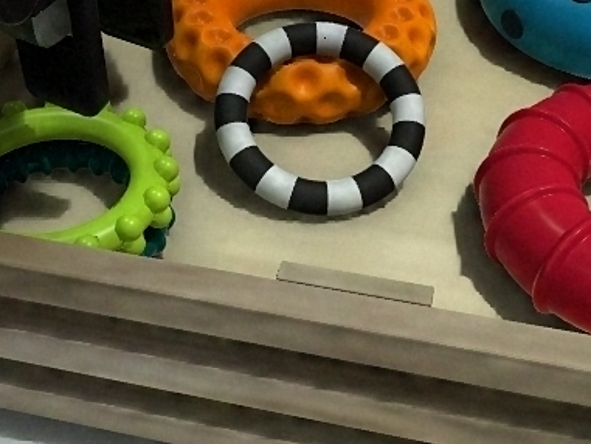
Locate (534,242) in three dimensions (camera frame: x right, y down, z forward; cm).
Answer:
(5.8, 0.5, 24.6)

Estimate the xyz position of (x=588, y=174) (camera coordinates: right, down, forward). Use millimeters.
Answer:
(81, -13, 282)

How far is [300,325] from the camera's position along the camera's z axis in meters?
0.191

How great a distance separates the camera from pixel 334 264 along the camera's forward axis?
0.887 feet

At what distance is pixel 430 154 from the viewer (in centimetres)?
30.4

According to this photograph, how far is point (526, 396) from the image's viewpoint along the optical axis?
0.201 m

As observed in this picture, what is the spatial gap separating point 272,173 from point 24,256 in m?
0.093

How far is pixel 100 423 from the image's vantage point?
0.229m

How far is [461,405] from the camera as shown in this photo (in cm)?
20.0

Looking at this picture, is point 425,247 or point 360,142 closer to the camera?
point 425,247

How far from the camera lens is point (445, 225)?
0.924 ft

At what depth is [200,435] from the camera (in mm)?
223

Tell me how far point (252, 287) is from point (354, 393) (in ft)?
0.099

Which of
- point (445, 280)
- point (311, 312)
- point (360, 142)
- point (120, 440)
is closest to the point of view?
point (311, 312)

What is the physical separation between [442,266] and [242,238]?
55 millimetres

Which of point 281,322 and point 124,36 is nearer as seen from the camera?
point 281,322

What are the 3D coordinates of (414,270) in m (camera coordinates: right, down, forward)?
(0.032, 0.013, 0.269)

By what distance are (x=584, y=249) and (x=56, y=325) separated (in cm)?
12.2

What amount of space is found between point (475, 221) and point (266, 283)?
10.4 cm

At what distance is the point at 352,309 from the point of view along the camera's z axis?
191mm

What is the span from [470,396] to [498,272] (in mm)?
73

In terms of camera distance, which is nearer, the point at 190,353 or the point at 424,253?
the point at 190,353

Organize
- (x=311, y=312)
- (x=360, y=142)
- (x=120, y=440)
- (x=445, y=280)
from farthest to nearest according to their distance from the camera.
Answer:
(x=360, y=142), (x=445, y=280), (x=120, y=440), (x=311, y=312)
